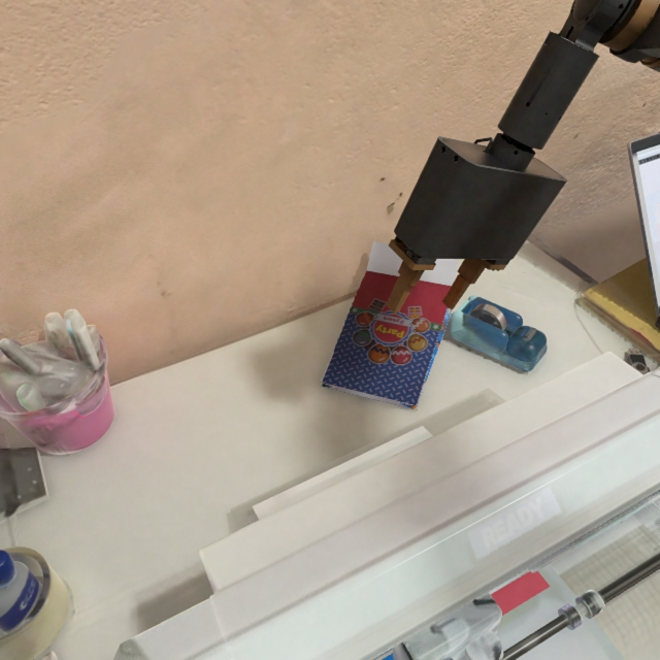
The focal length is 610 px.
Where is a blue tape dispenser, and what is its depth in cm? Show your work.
Location: (514, 348)
Edges: (455, 311), (545, 354)
Size in the image = sqrt((545 - 455)^2 + (354 - 311)^2) = 100 px
Real size ≈ 12.3 cm
Depth = focal length * real size / size in the image = 610 * 12.3 / 100 = 75.0 cm
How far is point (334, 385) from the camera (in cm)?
75.3
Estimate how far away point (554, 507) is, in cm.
45.8
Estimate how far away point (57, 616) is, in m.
0.559
